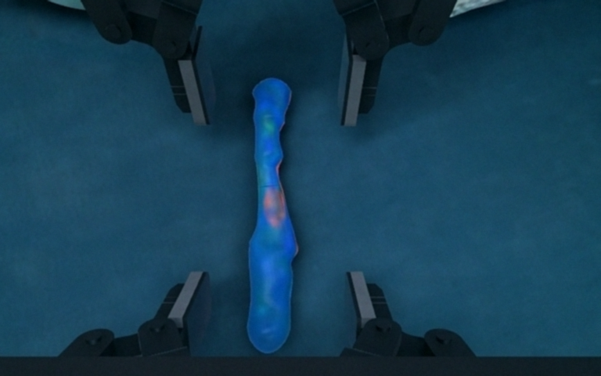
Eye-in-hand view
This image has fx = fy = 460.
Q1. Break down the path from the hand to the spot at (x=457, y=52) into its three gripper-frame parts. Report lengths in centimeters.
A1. right by 9.2, up by 9.7, forward by 7.8

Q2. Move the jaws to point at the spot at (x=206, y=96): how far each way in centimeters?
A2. left by 3.0, up by 8.0

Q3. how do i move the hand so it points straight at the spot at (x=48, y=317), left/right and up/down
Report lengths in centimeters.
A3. left by 10.7, down by 2.0

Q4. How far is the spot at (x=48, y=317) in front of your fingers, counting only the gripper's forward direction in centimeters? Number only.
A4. 1.4

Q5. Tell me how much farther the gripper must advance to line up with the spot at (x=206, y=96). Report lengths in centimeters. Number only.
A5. 2.5

